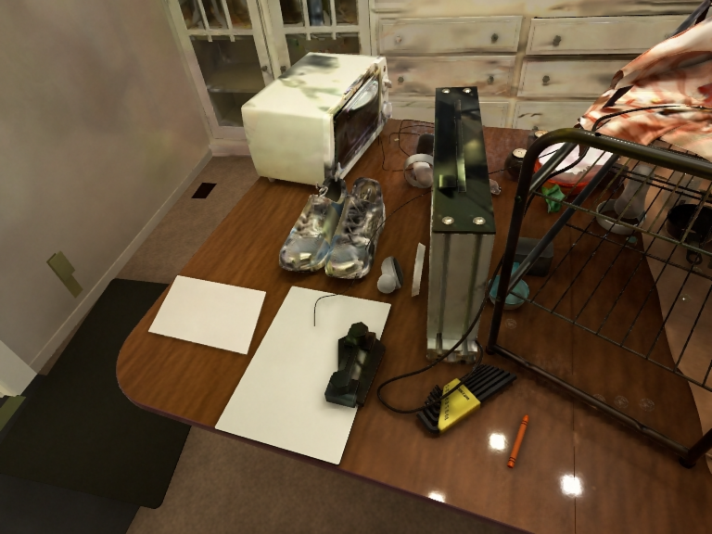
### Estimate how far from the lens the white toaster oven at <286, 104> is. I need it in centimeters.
Approx. 101 cm

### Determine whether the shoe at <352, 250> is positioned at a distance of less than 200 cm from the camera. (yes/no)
Yes

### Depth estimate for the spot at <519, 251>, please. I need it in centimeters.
Approx. 82 cm

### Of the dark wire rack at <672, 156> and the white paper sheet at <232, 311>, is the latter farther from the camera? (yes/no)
Yes

